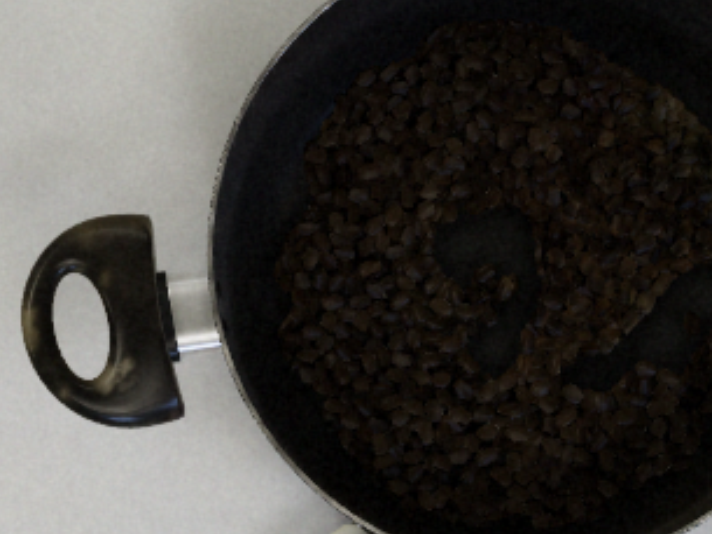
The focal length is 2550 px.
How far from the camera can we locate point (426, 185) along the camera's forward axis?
105.3 centimetres

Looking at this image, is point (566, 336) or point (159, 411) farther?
point (566, 336)

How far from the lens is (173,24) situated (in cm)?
108.0

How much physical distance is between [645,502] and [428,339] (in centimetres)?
11.1

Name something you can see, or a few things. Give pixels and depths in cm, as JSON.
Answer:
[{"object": "coffee beans", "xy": [367, 399], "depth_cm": 105.0}]

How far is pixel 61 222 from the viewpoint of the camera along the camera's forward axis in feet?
3.51

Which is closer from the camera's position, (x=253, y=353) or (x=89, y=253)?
(x=89, y=253)

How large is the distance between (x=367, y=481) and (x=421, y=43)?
0.18 metres

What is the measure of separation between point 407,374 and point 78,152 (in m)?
0.17

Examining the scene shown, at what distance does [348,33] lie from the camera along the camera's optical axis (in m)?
1.04

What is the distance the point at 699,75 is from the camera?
105.7 centimetres

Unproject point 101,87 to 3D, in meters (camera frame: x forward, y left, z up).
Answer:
(1.077, 0.108, 0.076)

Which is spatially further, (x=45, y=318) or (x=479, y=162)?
(x=479, y=162)

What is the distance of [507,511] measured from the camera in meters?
1.04

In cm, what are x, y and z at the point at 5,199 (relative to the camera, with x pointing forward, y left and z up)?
(107.1, 14.8, 2.9)

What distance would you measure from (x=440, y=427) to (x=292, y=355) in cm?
6.8

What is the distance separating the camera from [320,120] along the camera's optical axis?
106.6cm

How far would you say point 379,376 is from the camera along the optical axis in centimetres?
104.9
